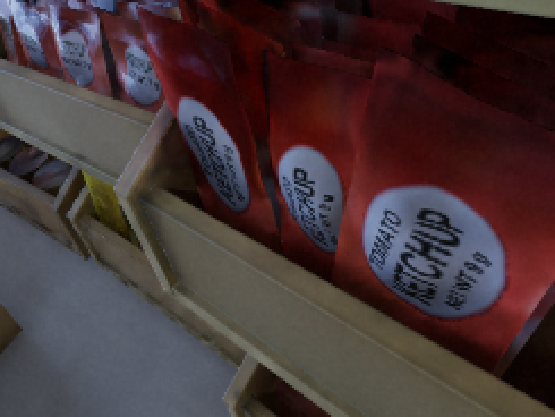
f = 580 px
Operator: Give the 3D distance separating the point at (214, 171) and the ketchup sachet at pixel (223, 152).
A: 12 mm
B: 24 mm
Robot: A
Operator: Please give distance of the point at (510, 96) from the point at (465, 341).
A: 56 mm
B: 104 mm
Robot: A
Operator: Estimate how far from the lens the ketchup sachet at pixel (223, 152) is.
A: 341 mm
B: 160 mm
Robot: B
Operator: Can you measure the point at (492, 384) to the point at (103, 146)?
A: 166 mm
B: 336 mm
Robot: A
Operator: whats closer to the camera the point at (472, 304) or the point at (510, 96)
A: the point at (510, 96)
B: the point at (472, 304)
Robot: A
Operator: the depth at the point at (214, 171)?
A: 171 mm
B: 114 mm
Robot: A
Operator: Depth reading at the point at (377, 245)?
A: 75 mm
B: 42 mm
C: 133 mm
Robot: C
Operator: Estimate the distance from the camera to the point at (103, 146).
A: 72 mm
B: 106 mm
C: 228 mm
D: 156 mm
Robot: C
